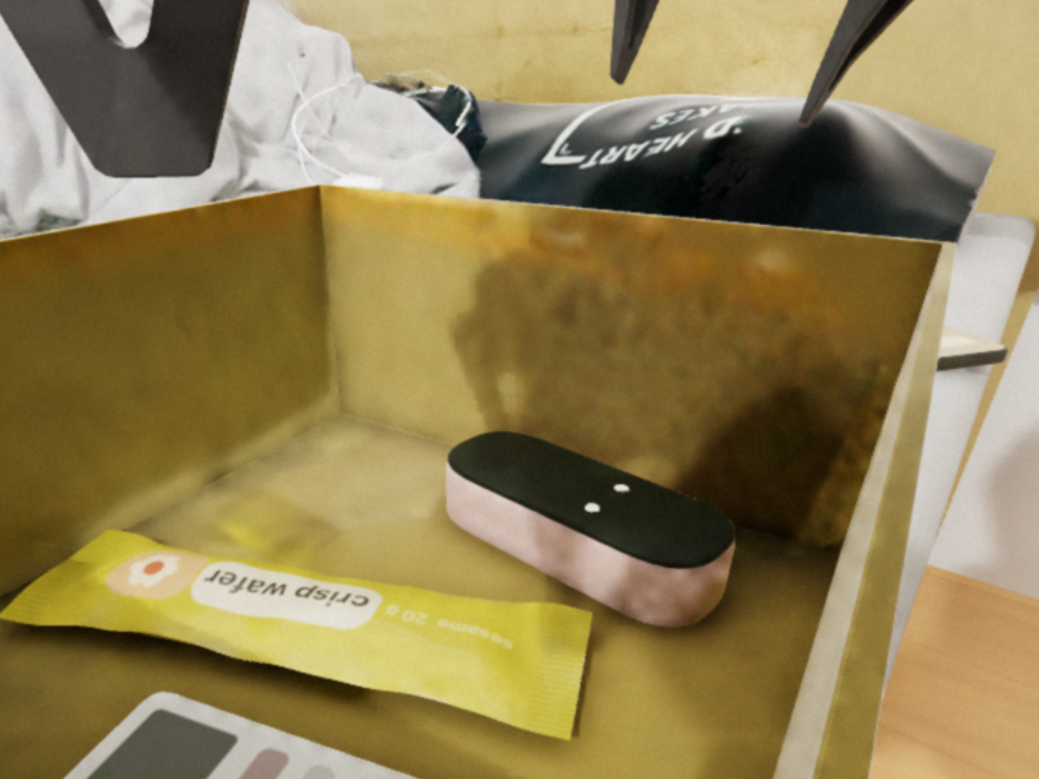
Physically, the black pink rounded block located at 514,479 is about 10.5 centimeters in length.
